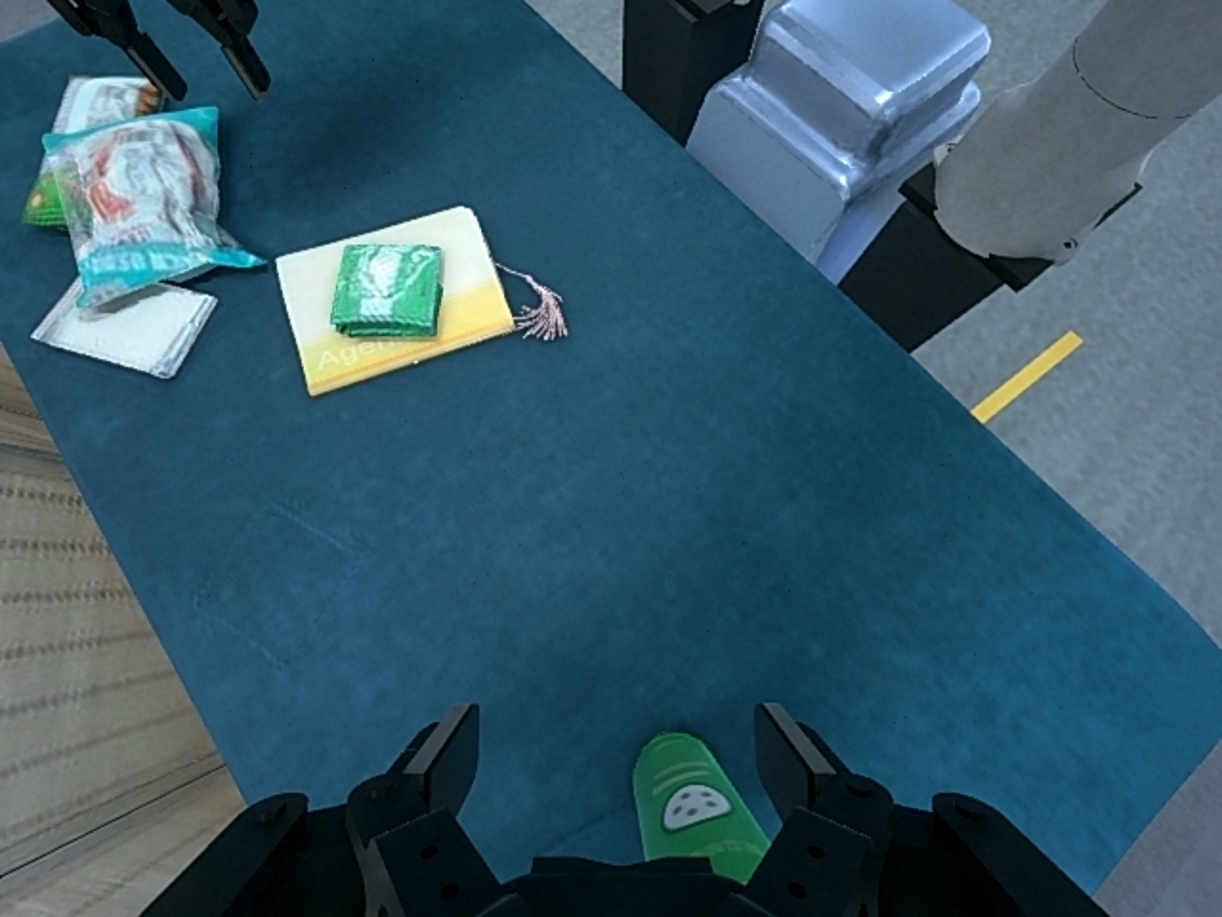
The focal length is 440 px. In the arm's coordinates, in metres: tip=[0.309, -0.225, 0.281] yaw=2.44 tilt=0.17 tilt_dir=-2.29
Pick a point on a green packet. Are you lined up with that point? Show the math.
Green packet: pixel (405, 287)
Spot straight below the gripper: (612, 630)
Offset right in the image ≈ -0.200 m
Offset up in the image ≈ 0.318 m
Image right, in the arm's axes = (cos(yaw), sin(yaw)) = (cos(2.44), sin(2.44)) = (-0.764, 0.645)
Image up, in the arm's axes = (-sin(yaw), cos(yaw)) = (-0.645, -0.764)
Move = offset right × image right + offset up × image up = -0.200 × (-0.764, 0.645) + 0.318 × (-0.645, -0.764) = (-0.052, -0.372) m
Goal = tip + move = (0.309, -0.225) + (-0.052, -0.372) = (0.257, -0.597) m
Distance to move = √((-0.052)² + (-0.372)²) = 0.376 m
Lined up (within 0.02 m)? 0.376 ≥ 0.02, so no
